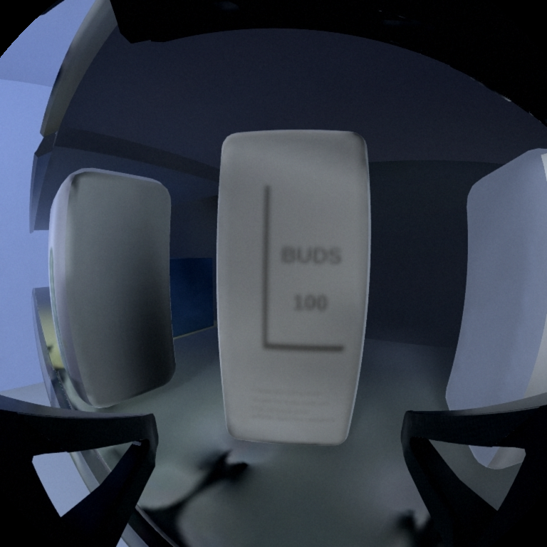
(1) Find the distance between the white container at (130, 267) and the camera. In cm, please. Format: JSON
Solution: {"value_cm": 13.1}
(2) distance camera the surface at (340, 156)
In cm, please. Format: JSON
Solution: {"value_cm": 9.5}
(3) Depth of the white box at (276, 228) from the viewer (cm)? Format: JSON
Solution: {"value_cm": 10.1}
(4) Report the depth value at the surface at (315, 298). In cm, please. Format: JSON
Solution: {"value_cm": 10.1}
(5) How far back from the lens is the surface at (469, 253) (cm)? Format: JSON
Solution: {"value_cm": 11.0}
